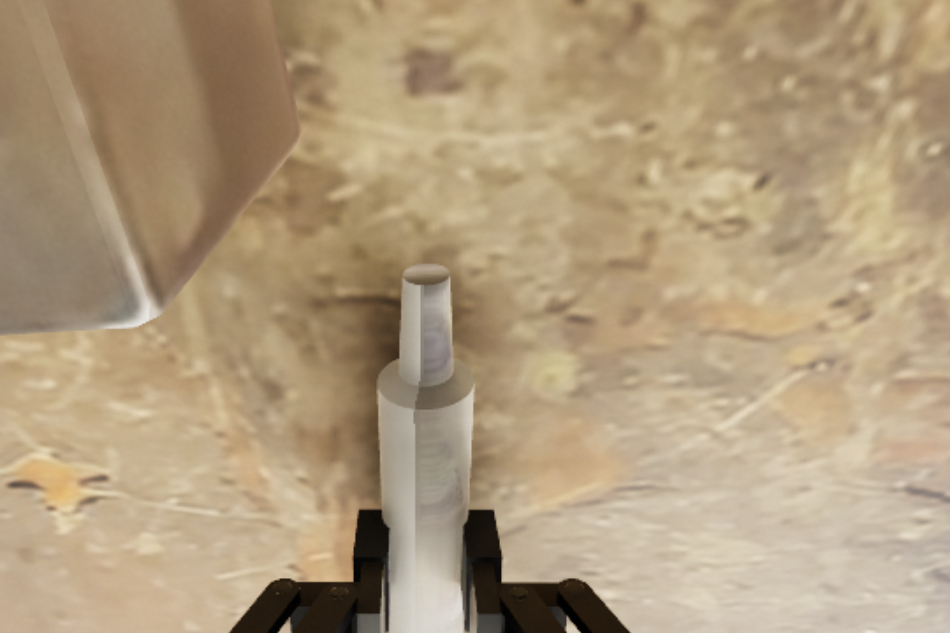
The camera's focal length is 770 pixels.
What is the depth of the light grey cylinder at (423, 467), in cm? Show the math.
True size ~ 1.7 cm
Edge pixels: (380, 467), (469, 467)
Size in pixels = 469 - 380 = 89 px
Depth = focal length * true size / size in pixels = 770 * 1.7 / 89 = 14.7 cm
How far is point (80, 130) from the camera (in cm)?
6.4
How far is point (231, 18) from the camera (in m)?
0.09
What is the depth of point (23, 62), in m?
0.06
